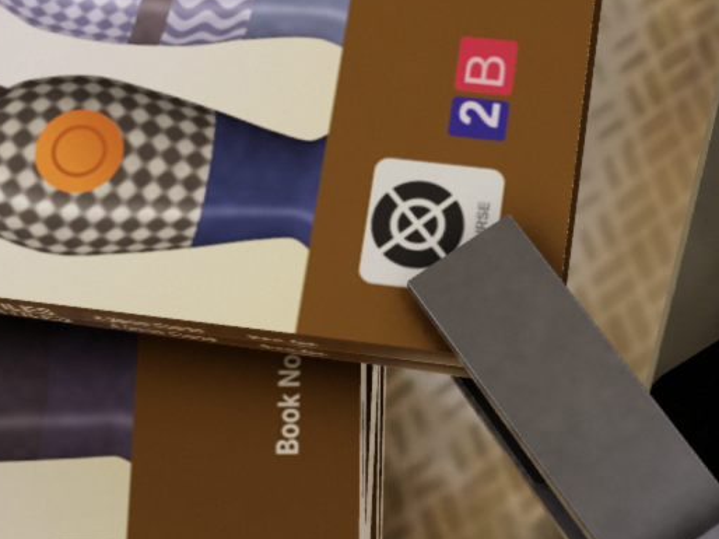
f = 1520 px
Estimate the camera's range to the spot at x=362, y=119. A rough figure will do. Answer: Estimated at 0.32m.
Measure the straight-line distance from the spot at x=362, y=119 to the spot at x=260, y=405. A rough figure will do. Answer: I get 0.07m.
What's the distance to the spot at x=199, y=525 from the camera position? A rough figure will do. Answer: 0.34m, roughly.
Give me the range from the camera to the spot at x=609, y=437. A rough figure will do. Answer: 0.29m.
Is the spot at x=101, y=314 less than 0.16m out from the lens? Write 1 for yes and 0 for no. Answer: 0
